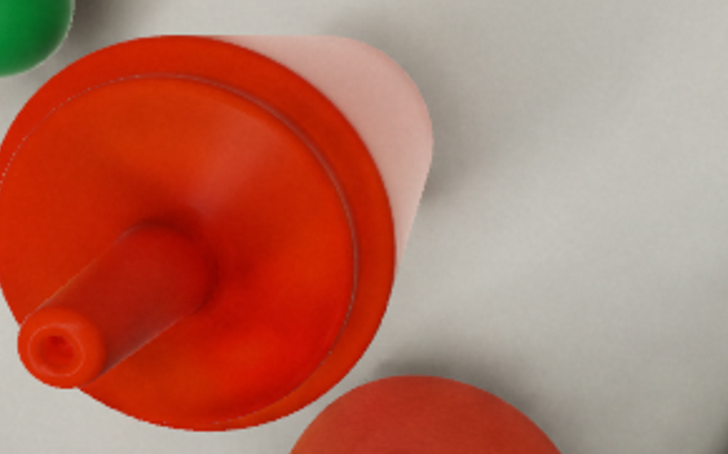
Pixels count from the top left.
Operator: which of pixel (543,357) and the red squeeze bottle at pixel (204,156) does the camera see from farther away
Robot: pixel (543,357)
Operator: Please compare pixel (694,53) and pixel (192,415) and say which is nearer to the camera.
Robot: pixel (192,415)
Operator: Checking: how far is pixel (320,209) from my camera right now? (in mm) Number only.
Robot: 75
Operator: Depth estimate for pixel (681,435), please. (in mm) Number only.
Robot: 173
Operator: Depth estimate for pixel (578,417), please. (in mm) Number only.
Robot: 174
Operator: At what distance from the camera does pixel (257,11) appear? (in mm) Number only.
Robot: 166
